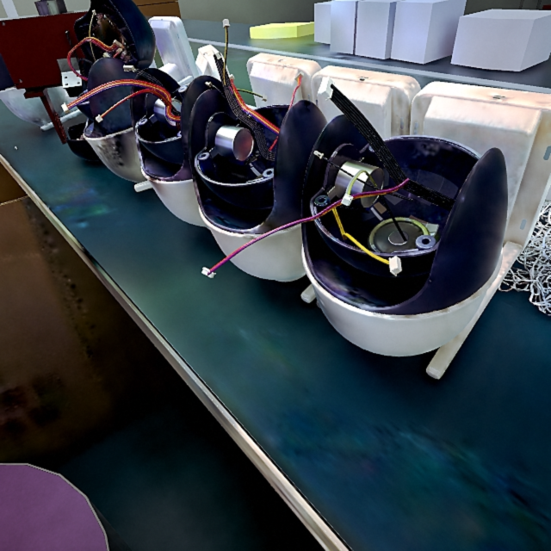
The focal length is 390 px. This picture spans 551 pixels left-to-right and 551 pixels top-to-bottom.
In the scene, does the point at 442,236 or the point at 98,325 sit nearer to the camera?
the point at 442,236

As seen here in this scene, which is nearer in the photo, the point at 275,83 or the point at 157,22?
the point at 275,83

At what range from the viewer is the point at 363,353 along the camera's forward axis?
30.3 cm

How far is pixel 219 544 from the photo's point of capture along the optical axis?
854 mm

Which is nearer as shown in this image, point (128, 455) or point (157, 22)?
point (157, 22)

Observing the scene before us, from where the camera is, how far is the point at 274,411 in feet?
0.881

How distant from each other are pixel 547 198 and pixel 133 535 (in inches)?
40.02

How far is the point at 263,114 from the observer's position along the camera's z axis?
32.7 cm

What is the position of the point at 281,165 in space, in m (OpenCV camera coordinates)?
(0.004, -0.071, 0.253)

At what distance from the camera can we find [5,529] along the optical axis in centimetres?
61.6

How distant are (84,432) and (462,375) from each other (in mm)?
1032

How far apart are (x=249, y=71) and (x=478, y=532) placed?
0.468 metres

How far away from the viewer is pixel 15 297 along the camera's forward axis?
0.758m

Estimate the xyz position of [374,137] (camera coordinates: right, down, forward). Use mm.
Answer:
(49, -68, 194)

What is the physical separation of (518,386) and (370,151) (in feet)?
0.626

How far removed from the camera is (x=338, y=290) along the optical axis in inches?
9.09

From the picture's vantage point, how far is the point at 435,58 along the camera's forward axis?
1063mm
